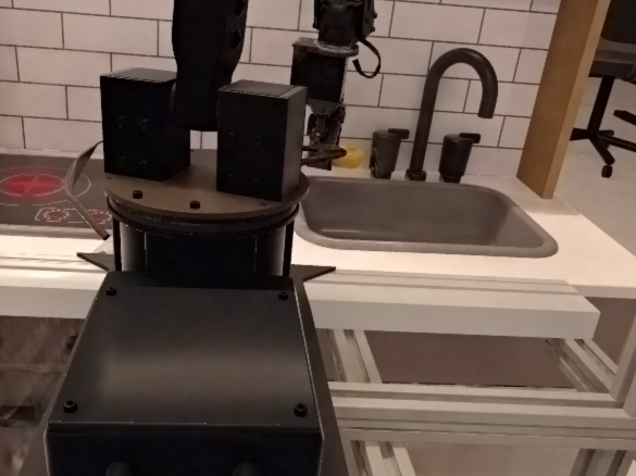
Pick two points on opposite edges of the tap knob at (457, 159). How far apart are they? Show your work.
True size ≈ 4.8 cm
Edges: (455, 177), (462, 132)
Size in pixels = √((462 − 455)² + (177 − 132)²) = 46 px
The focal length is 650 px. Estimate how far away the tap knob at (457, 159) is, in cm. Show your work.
Distance = focal length × true size / size in pixels = 650 × 4.8 / 46 = 67.8 cm
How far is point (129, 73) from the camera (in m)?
0.307
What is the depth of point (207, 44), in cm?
28.4
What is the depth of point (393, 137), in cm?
69.7
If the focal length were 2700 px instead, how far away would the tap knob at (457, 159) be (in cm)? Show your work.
Distance = focal length × true size / size in pixels = 2700 × 4.8 / 46 = 281.7 cm
